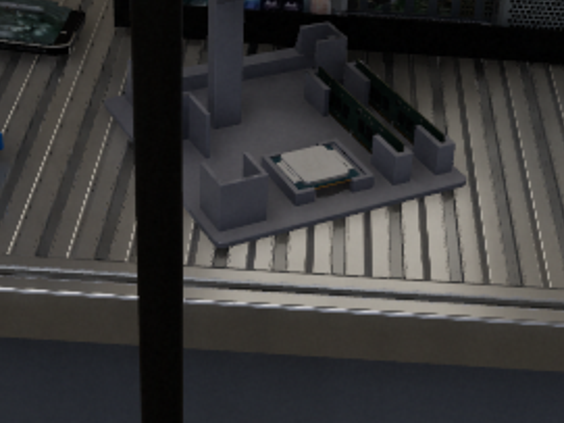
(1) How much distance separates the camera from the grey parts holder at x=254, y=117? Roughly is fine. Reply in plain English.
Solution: Close to 103 cm.
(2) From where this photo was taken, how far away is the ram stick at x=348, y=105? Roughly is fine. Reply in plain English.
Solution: I'd estimate 101 cm.
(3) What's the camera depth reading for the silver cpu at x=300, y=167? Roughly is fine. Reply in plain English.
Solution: Around 94 cm.
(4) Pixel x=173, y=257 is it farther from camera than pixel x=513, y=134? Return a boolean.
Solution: false
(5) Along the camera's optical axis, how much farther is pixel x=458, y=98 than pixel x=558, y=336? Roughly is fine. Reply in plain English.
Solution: By about 24 cm.
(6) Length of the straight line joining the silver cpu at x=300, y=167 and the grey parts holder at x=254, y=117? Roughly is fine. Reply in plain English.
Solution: Around 10 cm, point to point.
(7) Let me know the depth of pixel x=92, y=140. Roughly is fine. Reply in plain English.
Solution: 100 cm, roughly.
